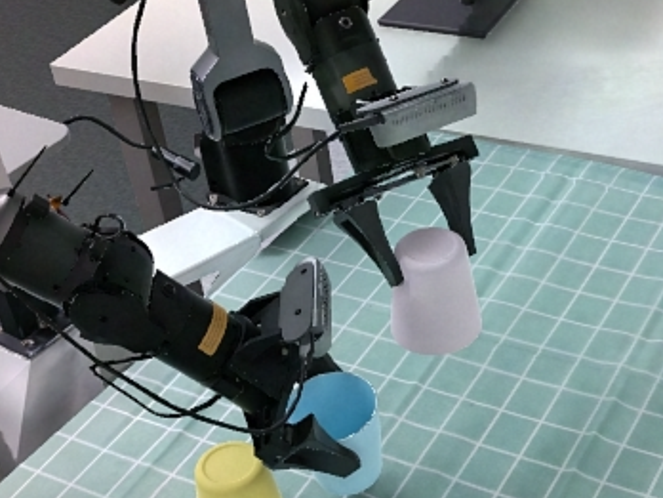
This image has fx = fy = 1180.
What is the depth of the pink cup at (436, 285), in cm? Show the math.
Real size ≈ 10.1 cm
Edge pixels: (436, 227), (436, 354)
Apparent size = 354 - 227 = 127 px
Distance from the camera = focal length * real size / apparent size = 1180 * 10.1 / 127 = 93.8 cm
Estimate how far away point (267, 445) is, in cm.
85.5
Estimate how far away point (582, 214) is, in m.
1.292
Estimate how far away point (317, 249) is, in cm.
129.3
